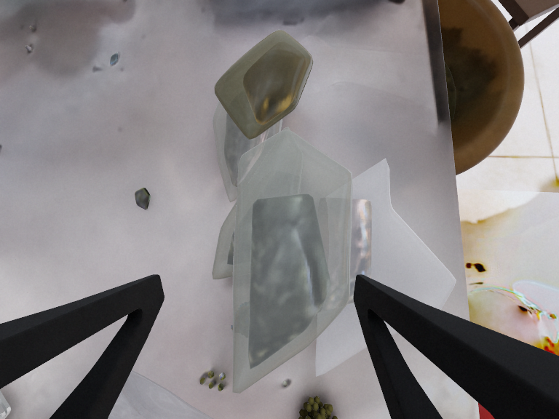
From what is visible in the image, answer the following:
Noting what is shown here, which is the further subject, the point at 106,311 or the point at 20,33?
the point at 20,33

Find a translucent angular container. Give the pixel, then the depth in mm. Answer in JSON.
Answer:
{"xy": [314, 241], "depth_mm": 124}

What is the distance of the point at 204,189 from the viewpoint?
0.190 meters

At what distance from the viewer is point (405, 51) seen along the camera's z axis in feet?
0.696

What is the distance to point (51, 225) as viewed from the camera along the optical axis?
0.609 feet

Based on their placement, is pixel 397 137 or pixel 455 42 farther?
pixel 455 42

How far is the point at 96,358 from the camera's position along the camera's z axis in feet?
0.553

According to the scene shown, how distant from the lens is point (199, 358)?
0.168 meters

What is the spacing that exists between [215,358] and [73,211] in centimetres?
18.5

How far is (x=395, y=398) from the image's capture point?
0.207 ft

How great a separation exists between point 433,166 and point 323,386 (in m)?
0.218

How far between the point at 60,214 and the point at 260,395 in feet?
0.781

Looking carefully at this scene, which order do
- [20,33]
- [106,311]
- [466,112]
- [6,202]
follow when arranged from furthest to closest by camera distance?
[466,112] > [20,33] > [6,202] > [106,311]

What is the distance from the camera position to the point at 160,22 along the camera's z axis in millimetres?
219

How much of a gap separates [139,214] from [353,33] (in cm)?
28.4

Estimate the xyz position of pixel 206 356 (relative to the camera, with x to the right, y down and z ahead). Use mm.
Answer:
(-61, 122, 169)

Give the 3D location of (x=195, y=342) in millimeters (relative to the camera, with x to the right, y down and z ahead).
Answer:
(-71, 112, 170)

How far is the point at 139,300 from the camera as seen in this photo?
79 mm
